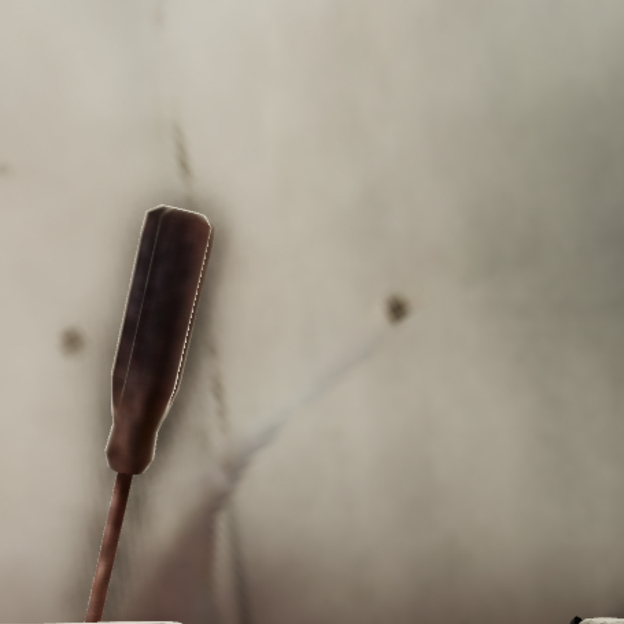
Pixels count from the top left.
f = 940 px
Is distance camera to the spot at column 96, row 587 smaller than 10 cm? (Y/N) N
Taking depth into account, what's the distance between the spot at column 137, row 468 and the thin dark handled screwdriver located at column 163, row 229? 4.9 cm
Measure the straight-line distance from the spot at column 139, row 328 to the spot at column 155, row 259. 1.4 cm
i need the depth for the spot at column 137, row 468 19.5 cm
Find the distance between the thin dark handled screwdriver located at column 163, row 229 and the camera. 18.6 cm
